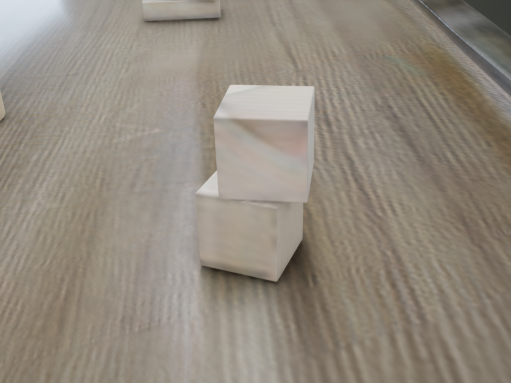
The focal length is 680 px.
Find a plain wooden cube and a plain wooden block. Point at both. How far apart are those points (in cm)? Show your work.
Plain wooden cube: at (284, 131), depth ≈ 20.9 cm
Plain wooden block: at (242, 228), depth ≈ 22.9 cm
Difference in the image plane ≈ 3.4 cm
Depth difference = 22.9 − 20.9 = 2.0 cm
Distance = √(difference in the image plane² + depth difference²) = √(3.4² + 2.0²) = 3.9 cm
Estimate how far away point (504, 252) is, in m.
0.248
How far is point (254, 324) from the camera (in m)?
0.218
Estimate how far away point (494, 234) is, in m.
0.258
